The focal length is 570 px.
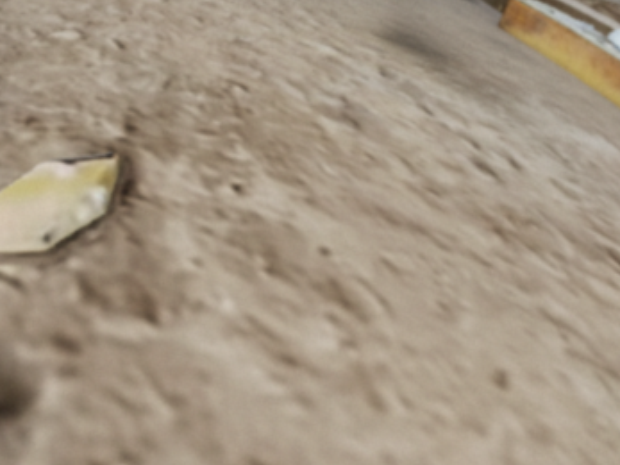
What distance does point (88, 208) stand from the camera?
199 millimetres

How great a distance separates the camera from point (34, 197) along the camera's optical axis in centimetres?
19.4

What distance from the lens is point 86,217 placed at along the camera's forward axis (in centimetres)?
19.6

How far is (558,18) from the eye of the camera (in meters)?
0.764

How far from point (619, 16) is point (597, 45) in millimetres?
601

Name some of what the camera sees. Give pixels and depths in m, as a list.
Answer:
- flat pale-yellow scrap (8, 215): 0.182 m

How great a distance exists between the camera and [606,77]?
0.679 m

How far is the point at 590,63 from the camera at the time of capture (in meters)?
0.700

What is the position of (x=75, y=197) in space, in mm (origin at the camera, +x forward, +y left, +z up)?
(199, 88, 14)

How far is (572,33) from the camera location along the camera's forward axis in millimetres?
722

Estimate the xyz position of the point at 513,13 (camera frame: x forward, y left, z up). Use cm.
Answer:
(81.8, -32.9, 34.6)

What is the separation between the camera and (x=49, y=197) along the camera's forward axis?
0.195 metres

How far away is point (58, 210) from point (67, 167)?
0.029 meters

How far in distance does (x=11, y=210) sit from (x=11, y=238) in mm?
15

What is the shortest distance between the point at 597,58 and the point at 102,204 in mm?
716
